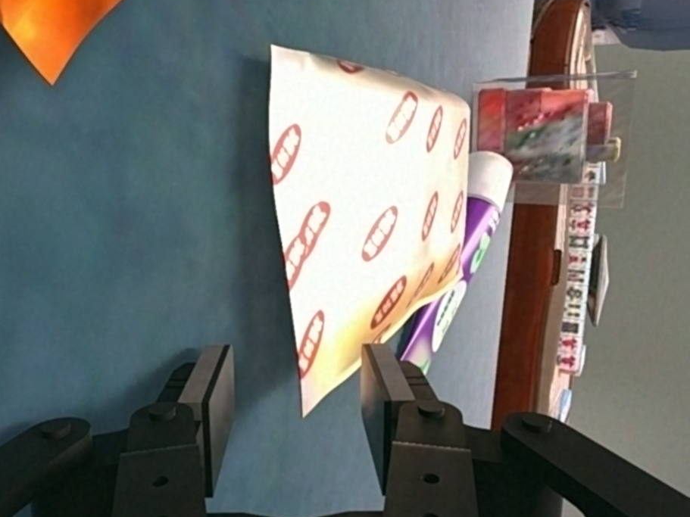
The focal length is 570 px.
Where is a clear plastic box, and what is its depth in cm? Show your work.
Location: (547, 139)
Edge pixels: (551, 204), (555, 75)
Size in the image = √((555 - 551)² + (204 - 75)²) = 129 px
Real size ≈ 9.1 cm
Depth = focal length · real size / size in the image = 570 · 9.1 / 129 = 40.2 cm
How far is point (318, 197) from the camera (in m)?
0.18
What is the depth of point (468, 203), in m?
0.34
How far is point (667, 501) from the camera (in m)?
0.08
